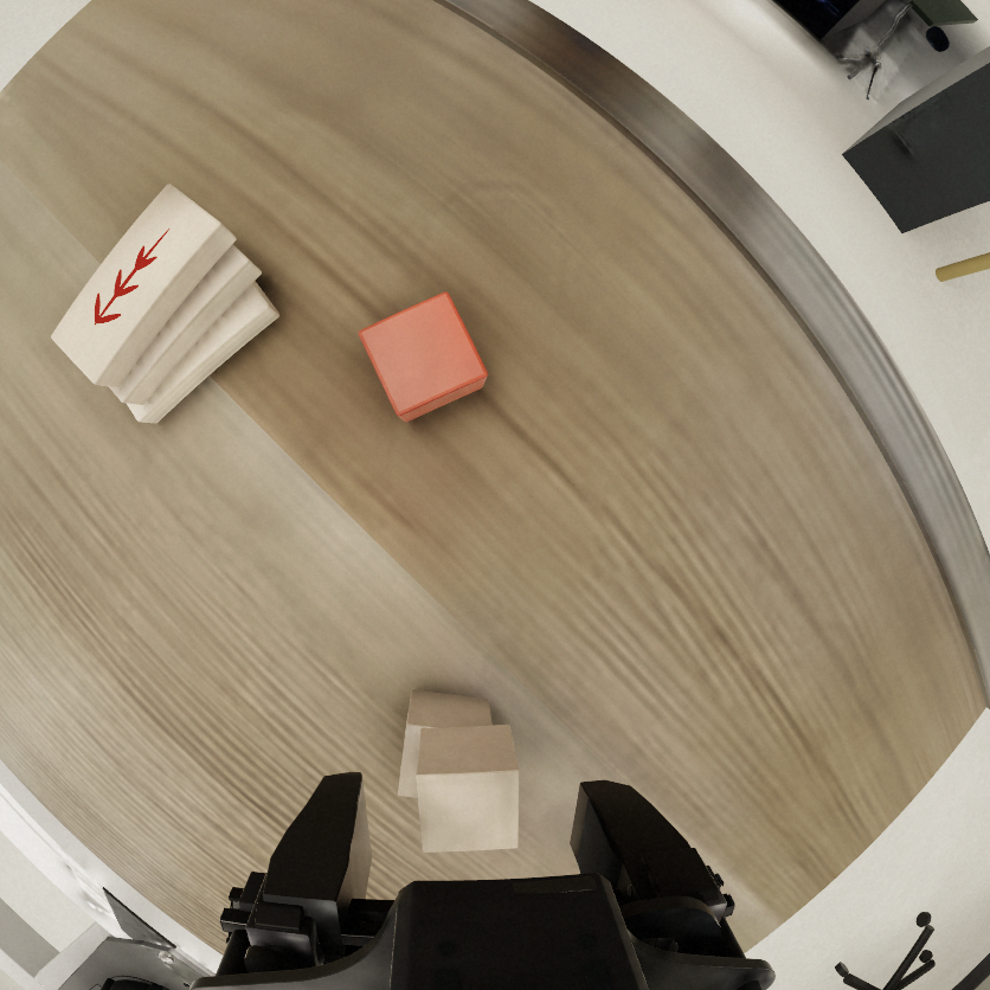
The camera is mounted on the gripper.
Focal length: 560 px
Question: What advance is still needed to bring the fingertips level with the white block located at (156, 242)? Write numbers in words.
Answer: thirty-one millimetres

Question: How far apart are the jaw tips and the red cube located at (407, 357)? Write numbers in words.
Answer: one hundred twenty-five millimetres

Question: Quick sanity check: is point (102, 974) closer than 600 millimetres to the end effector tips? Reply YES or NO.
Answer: YES

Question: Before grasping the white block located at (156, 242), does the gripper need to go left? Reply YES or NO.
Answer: YES

